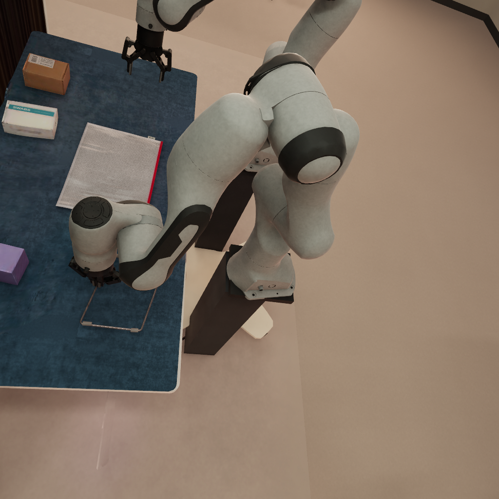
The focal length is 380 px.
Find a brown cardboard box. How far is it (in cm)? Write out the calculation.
Position in the image: (52, 74)
Opposite edges: (42, 90), (50, 58)
Apparent size = sqrt((50 - 42)**2 + (90 - 58)**2) = 33 px
True size ~ 10.9 cm
Depth = focal length * true size / apparent size = 380 * 10.9 / 33 = 125.5 cm
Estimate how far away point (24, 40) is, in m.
1.502
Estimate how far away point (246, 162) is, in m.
0.598
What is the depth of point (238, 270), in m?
1.114
